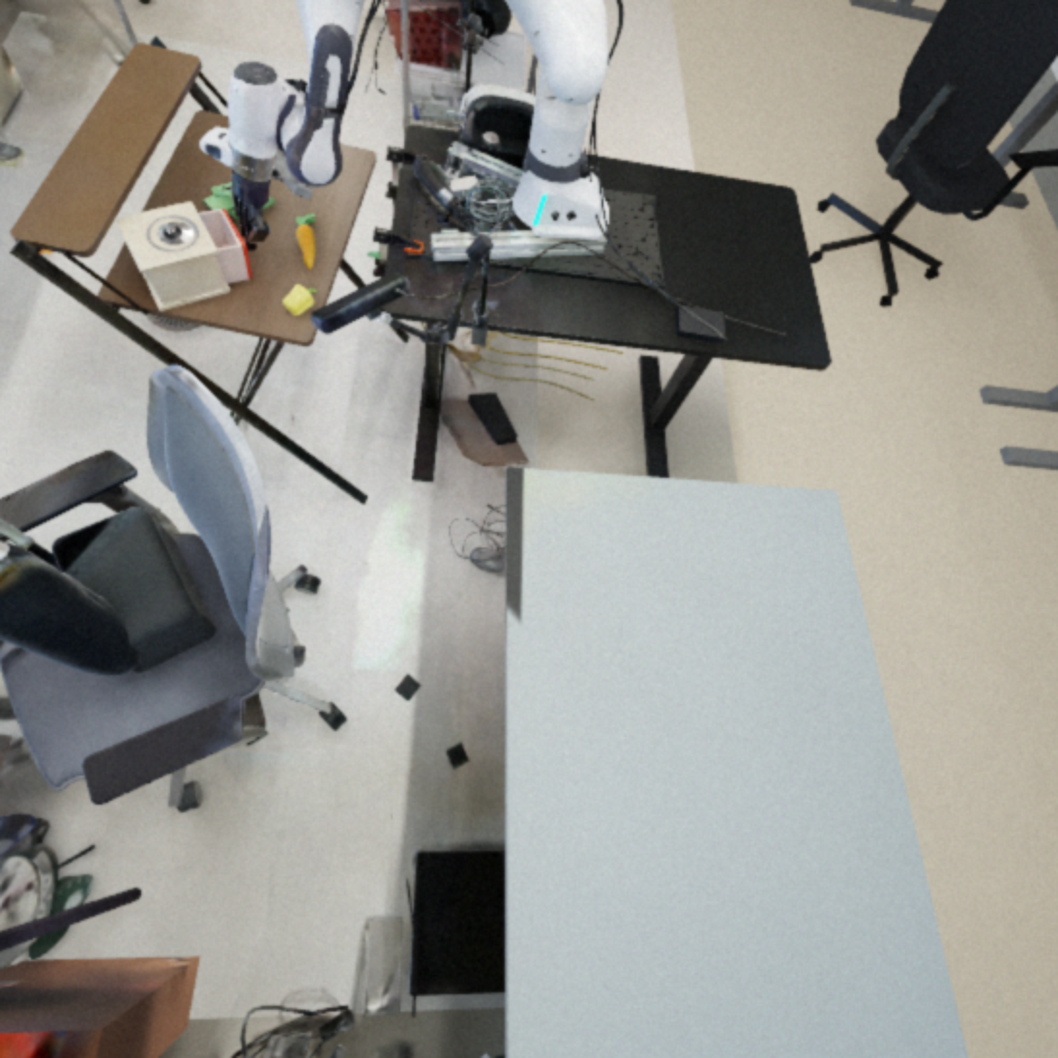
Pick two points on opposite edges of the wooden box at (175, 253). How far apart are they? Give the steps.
Real size ~ 15.4 cm
Opposite edges: (139, 270), (210, 237)
Size in the image = sqrt((210 - 139)**2 + (270 - 237)**2) = 78 px
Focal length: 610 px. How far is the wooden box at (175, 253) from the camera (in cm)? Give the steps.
Distance = focal length * real size / size in the image = 610 * 15.4 / 78 = 120.4 cm
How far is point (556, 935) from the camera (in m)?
0.955
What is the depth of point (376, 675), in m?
1.772
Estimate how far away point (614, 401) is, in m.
2.288
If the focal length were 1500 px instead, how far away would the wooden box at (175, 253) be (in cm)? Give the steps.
Distance = focal length * real size / size in the image = 1500 * 15.4 / 78 = 296.2 cm
